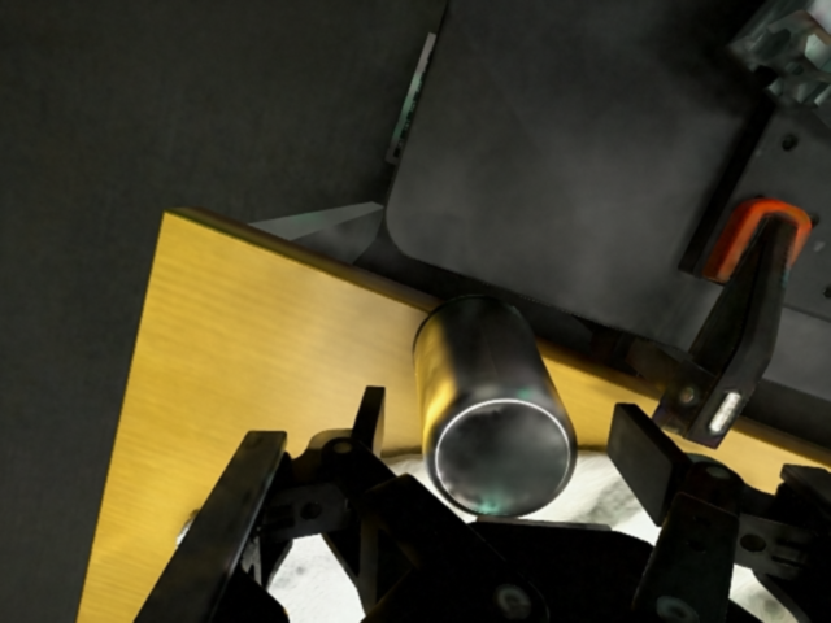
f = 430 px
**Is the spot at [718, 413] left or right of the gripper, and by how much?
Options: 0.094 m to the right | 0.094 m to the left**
0.094 m to the right

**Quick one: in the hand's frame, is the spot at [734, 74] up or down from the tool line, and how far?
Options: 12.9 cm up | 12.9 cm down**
12.9 cm up

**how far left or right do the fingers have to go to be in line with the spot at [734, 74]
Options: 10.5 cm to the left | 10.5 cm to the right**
10.5 cm to the right

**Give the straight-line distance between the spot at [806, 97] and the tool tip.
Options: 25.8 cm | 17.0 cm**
17.0 cm

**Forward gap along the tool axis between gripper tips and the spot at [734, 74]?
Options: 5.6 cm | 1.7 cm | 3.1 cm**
5.6 cm

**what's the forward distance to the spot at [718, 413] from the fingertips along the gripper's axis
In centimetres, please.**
0.8 cm

